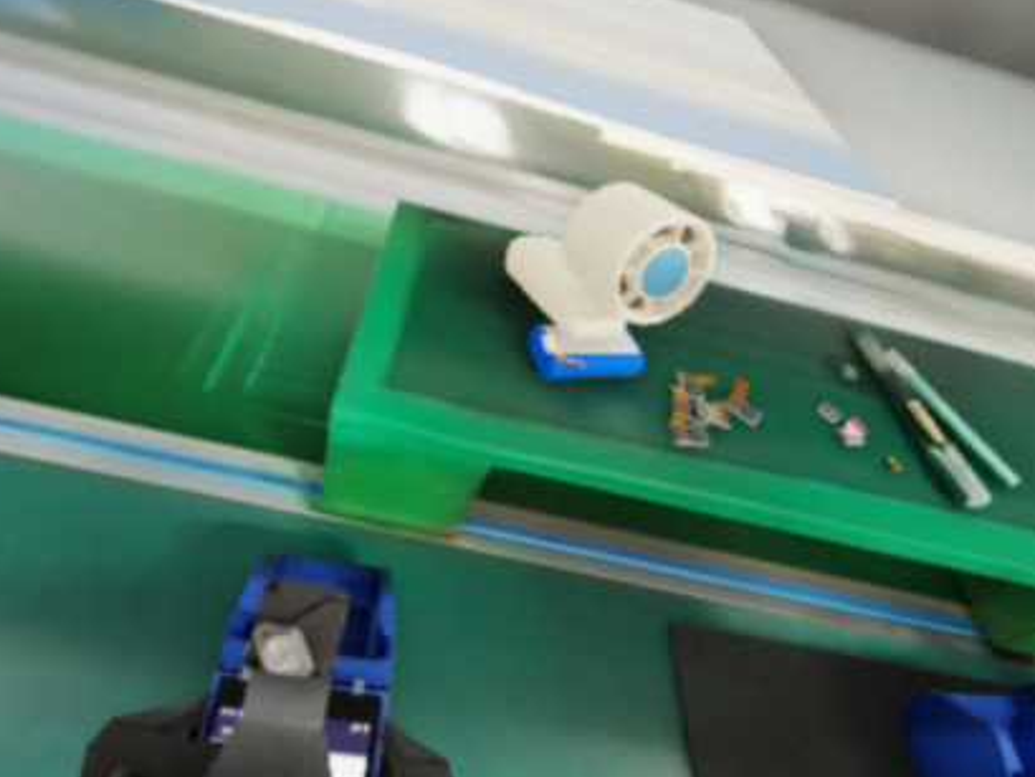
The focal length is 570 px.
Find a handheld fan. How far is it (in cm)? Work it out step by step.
Pixel: (649, 267)
Opposite edges: (580, 202), (653, 323)
Apparent size = sqrt((653 - 580)^2 + (323 - 202)^2) = 141 px
Real size: about 7.9 cm
Distance from the camera = focal length * real size / apparent size = 570 * 7.9 / 141 = 31.9 cm
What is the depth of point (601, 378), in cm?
37.7
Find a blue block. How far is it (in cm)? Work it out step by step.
Pixel: (601, 360)
Opposite edges: (531, 351), (642, 351)
Apparent size = 642 - 531 = 111 px
Real size: about 7.2 cm
Distance from the camera = focal length * real size / apparent size = 570 * 7.2 / 111 = 37.0 cm
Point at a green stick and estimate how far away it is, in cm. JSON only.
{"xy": [942, 406], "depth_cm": 42.7}
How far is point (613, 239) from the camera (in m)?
0.292
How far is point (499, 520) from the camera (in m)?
0.411
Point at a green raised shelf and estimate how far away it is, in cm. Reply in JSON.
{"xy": [431, 434], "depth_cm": 31.8}
